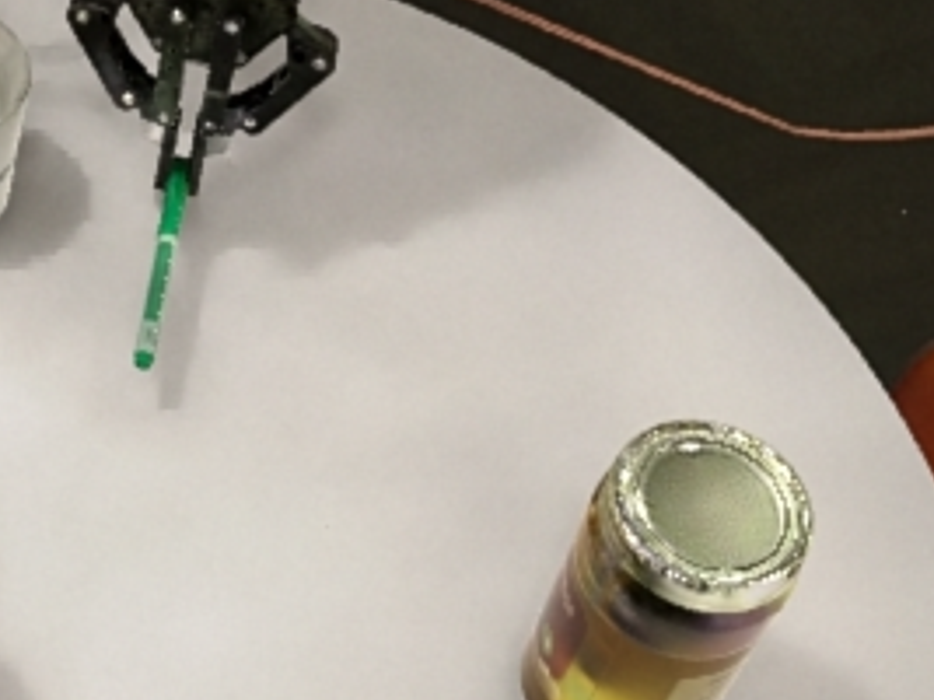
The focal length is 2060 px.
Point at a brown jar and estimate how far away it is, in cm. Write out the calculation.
Pixel: (659, 656)
Opposite edges: (546, 595), (726, 690)
Size in pixels = √((726 - 546)² + (690 - 595)²) = 204 px
Physical size ≈ 8.5 cm
Distance = focal length · physical size / size in pixels = 2060 · 8.5 / 204 = 85.8 cm
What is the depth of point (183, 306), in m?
1.039
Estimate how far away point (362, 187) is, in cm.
110.1
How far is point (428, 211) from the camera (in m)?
1.098
